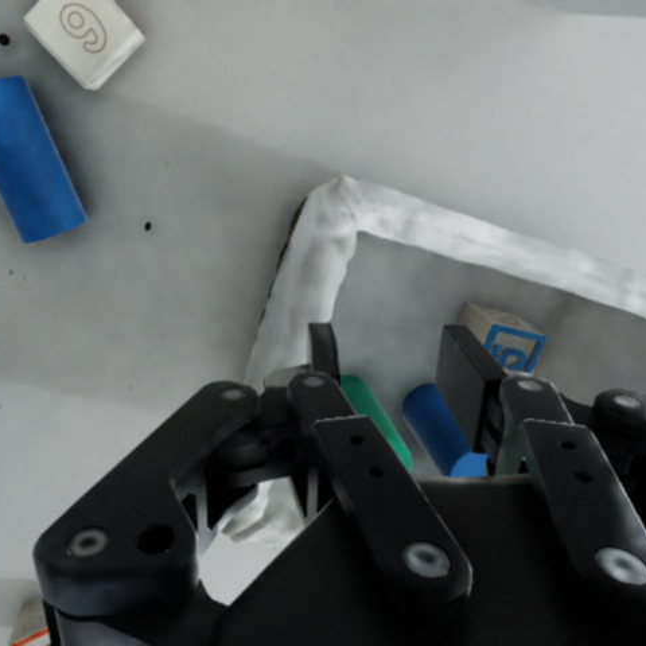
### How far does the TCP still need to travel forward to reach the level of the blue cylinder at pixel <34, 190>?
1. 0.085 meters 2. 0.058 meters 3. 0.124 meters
2.

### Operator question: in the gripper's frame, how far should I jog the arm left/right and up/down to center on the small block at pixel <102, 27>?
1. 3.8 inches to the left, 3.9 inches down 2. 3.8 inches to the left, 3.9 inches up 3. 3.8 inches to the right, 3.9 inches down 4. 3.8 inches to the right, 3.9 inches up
2.

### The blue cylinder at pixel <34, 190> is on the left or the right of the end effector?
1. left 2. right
1.

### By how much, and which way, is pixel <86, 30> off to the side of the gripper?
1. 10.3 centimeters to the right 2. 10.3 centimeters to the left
2.

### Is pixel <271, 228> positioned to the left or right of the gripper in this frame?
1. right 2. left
2.

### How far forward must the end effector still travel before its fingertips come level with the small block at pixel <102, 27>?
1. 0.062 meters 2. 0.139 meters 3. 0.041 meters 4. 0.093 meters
1.

